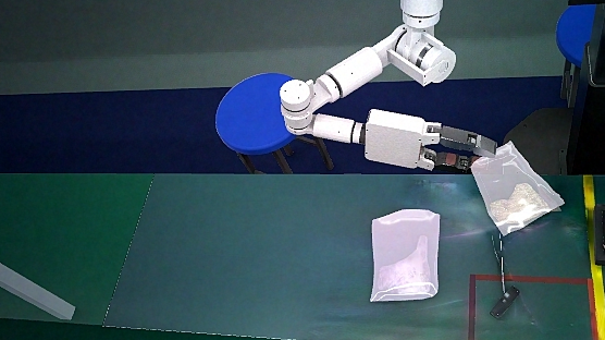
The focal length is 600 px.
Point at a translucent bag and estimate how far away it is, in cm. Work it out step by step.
Pixel: (406, 238)
Opposite edges: (373, 254), (437, 255)
Size in the image = sqrt((437 - 373)^2 + (255 - 254)^2) = 64 px
Actual size ≈ 13.5 cm
Depth = focal length * actual size / size in the image = 600 * 13.5 / 64 = 126.6 cm
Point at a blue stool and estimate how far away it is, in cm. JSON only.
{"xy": [247, 124], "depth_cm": 195.9}
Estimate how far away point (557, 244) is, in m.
1.23
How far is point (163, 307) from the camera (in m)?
1.33
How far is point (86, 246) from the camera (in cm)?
146.9
